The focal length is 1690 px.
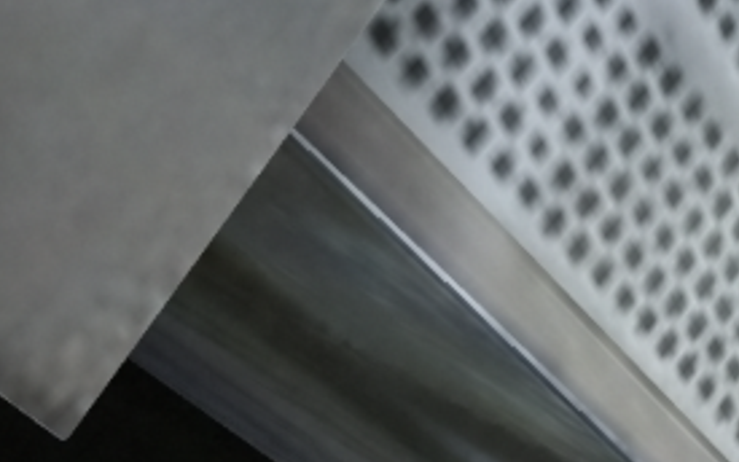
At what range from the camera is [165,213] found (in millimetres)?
145

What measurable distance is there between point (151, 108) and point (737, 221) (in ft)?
0.285

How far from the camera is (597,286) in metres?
0.188

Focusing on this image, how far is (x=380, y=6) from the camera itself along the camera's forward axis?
15.9cm

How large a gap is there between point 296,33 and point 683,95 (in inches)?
2.30

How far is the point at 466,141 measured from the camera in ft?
0.559

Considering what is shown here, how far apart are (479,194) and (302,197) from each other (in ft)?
0.062

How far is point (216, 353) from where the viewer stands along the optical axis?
1.412ft

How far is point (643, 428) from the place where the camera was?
7.82 inches

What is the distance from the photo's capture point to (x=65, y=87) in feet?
0.447

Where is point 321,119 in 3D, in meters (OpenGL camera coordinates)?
(-0.004, 0.010, -0.157)

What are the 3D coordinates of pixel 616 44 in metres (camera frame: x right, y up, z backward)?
(0.027, 0.020, -0.181)

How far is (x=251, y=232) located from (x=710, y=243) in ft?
0.198

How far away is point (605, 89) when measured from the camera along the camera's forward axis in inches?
7.14

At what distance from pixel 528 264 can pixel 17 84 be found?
6.5 cm

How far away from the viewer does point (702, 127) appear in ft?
0.633

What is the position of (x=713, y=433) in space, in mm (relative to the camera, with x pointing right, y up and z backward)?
(43, -25, -209)
